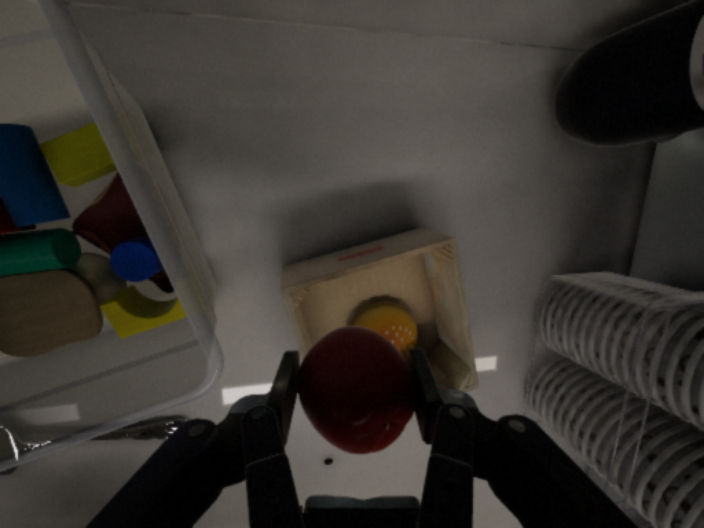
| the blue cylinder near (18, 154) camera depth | 191 millimetres |
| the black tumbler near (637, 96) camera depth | 209 millimetres |
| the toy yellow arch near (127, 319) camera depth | 220 millimetres |
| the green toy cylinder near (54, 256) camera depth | 203 millimetres |
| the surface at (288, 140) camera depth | 246 millimetres |
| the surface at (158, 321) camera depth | 225 millimetres |
